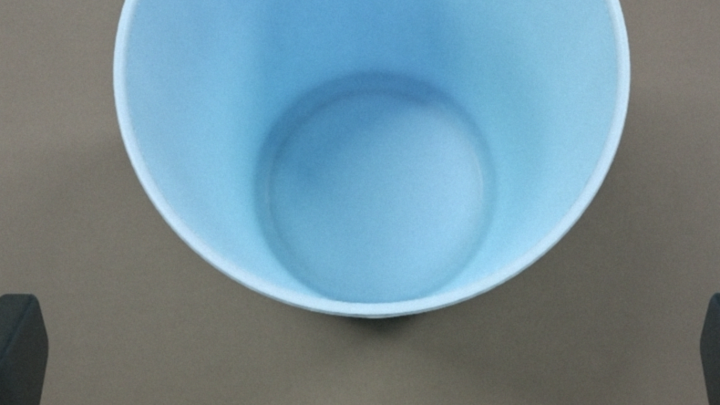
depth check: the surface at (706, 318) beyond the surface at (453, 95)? no
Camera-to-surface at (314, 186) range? 24.0 centimetres.
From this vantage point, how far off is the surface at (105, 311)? It's roughly 23.8 centimetres from the lens.
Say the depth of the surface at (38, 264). The depth is 24.1 centimetres.
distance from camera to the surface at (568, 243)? It's 24.0 centimetres away.
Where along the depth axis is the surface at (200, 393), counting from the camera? The depth is 23.4 centimetres.
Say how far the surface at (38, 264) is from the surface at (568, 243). Close to 11.5 centimetres.
